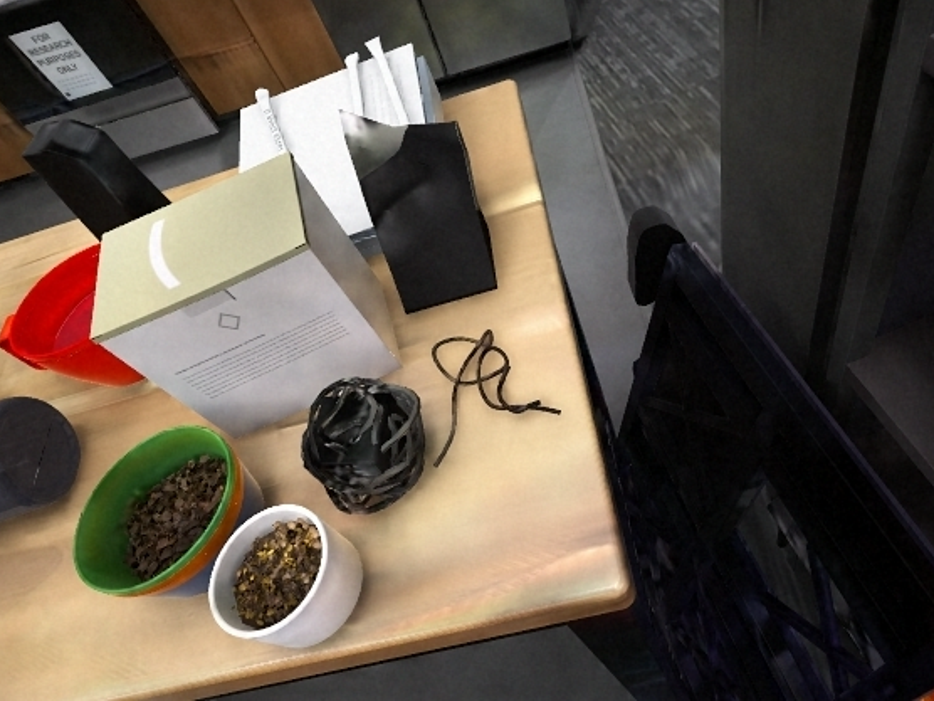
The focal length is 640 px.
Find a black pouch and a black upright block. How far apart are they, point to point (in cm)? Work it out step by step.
Black pouch: at (454, 266), depth ≈ 55.6 cm
Black upright block: at (79, 173), depth ≈ 61.0 cm
Difference across the image ≈ 37.5 cm
Depth difference = 61.0 − 55.6 = 5.4 cm
Total distance = √(difference across the image² + depth difference²) = √(37.5² + 5.4²) = 37.9 cm
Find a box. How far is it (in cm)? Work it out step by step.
Pixel: (234, 320)
Edge pixels: (121, 359), (359, 253)
Size in the image = √((359 − 121)² + (359 − 253)²) = 261 px
Real size ≈ 18.8 cm
Distance from the camera = focal length × real size / size in the image = 640 × 18.8 / 261 = 46.1 cm
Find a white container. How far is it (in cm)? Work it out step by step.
Pixel: (318, 606)
Edge pixels: (223, 548), (350, 612)
Size in the image = √((350 − 223)² + (612 − 548)²) = 142 px
Real size ≈ 9.2 cm
Distance from the camera = focal length × real size / size in the image = 640 × 9.2 / 142 = 41.5 cm
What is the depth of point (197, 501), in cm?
47.1
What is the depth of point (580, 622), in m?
0.47
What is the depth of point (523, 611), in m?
0.40
